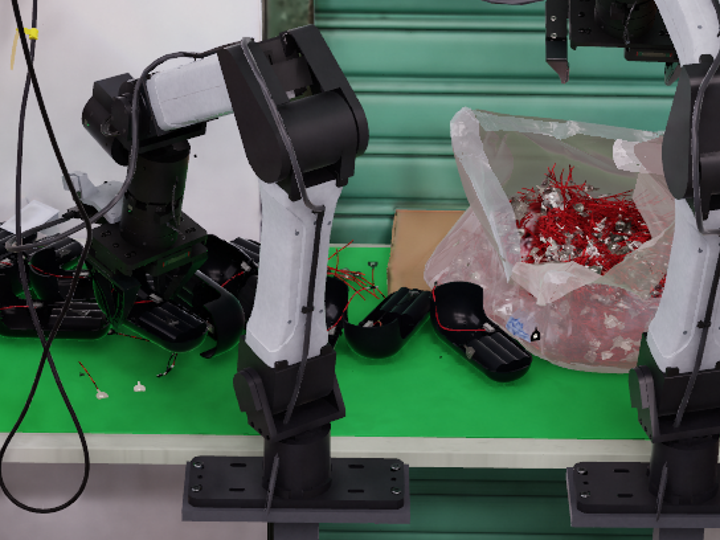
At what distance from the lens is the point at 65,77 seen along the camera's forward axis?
3.01 m

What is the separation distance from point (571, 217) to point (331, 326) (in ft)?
0.93

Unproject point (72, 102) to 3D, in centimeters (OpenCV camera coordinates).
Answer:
(-30.6, -17.8, 302.4)

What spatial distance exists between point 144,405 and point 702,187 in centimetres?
66.2

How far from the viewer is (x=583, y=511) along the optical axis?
2.62m

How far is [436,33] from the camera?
3.01 m

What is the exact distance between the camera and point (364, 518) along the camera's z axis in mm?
2618

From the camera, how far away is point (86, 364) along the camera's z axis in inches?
112.27

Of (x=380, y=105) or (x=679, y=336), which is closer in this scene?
(x=679, y=336)

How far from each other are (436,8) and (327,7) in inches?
4.51

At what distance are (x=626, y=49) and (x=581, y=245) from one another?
12.72 inches

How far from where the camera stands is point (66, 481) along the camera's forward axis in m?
3.27

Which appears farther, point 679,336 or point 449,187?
point 449,187

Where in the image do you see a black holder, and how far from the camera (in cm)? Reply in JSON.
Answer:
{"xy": [400, 316], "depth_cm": 289.3}

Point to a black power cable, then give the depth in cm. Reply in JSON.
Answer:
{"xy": [16, 11], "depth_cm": 228.8}

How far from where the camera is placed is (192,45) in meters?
2.99

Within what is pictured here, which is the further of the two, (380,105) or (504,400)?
(380,105)

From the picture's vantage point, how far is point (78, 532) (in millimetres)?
3311

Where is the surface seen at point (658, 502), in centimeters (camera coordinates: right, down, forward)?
(27.5, 21.4, 261.8)
